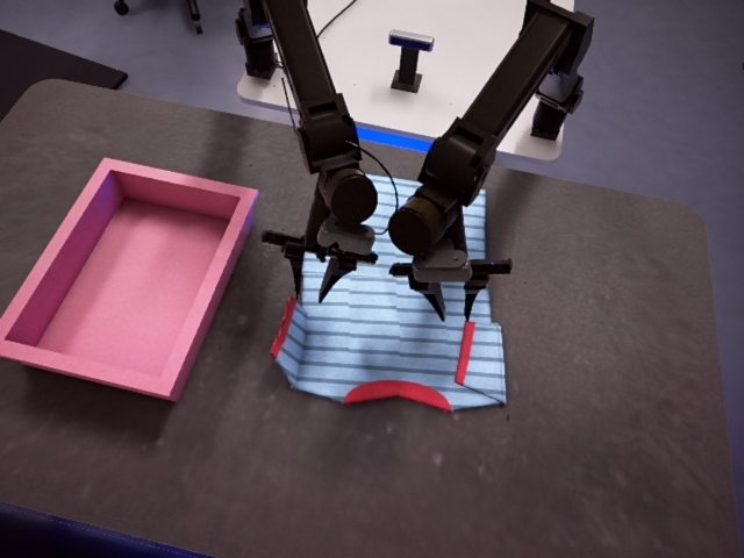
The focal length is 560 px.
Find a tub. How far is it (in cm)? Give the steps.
Position in the image: (134, 326)
Edge pixels: (51, 240), (216, 309)
Apparent size = sqrt((216 - 51)^2 + (309 - 240)^2) = 179 px
True size: about 27.6 cm
Depth = focal length * true size / apparent size = 560 * 27.6 / 179 = 86.3 cm
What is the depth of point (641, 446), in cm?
82.2
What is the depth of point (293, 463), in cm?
78.8
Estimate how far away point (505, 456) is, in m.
0.806
